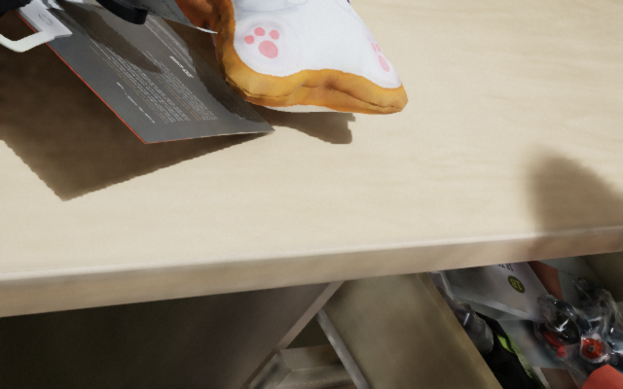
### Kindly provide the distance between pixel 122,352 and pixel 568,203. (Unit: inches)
17.3 inches

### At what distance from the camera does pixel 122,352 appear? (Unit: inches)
38.0 inches

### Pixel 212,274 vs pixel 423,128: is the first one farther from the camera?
no

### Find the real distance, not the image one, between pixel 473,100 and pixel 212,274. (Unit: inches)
11.5 inches

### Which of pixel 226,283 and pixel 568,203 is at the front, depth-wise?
pixel 226,283

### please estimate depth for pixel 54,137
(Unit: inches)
18.1 inches

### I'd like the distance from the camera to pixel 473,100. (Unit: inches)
27.9 inches

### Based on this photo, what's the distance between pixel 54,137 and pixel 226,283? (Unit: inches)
3.7 inches

